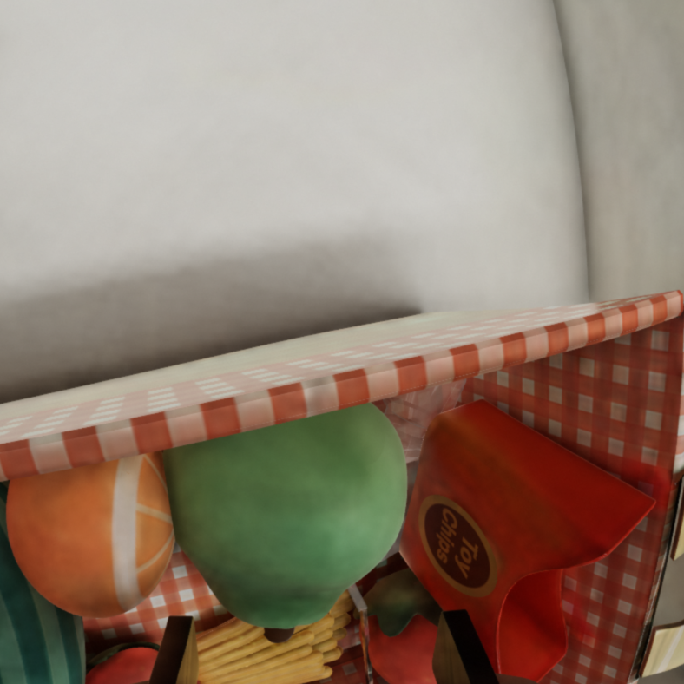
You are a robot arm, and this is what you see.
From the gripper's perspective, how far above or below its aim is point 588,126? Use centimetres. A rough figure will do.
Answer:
15 cm up.
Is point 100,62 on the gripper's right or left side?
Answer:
Left.
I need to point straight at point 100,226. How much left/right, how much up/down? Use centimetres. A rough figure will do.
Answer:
6 cm left; 11 cm up.
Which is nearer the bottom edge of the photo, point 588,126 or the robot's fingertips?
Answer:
The robot's fingertips.
